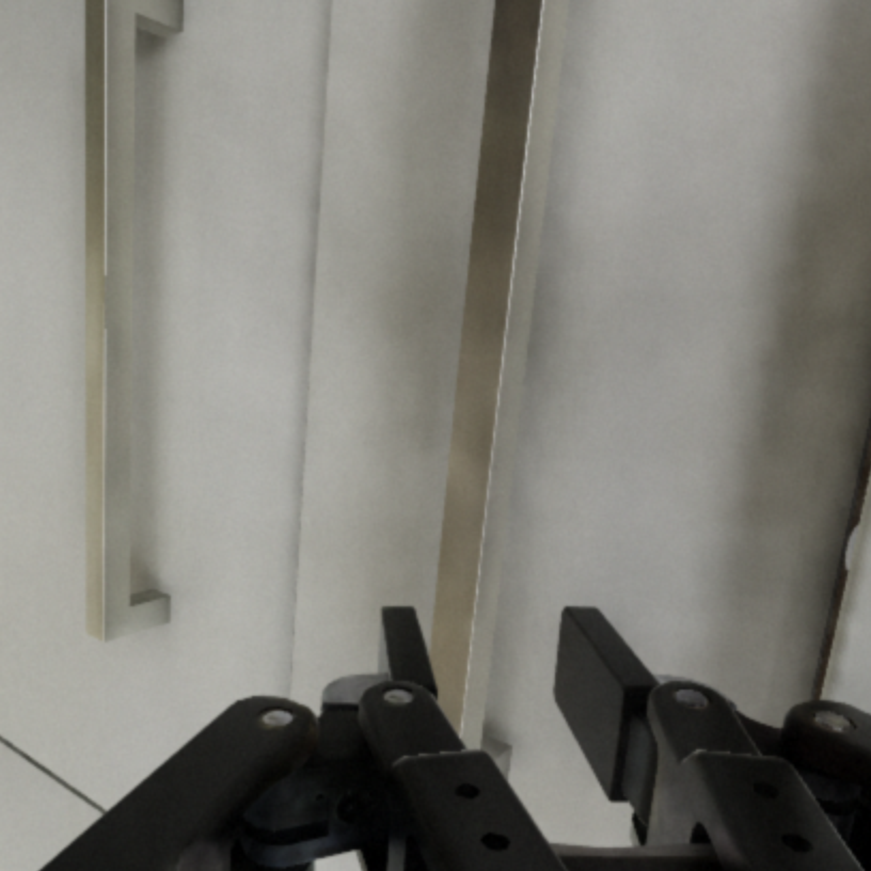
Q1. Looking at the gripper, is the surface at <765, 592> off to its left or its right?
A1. right

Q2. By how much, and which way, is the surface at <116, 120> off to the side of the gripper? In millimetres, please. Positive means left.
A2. 104

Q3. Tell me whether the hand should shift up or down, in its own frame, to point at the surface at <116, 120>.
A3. up

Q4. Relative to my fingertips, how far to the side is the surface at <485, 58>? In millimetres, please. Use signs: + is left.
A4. -9

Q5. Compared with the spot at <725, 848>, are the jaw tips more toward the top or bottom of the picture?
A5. top

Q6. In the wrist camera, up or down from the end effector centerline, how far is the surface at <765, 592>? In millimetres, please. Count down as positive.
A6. -6

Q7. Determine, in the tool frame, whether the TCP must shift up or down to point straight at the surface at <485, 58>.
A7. up

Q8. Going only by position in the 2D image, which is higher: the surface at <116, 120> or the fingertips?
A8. the surface at <116, 120>

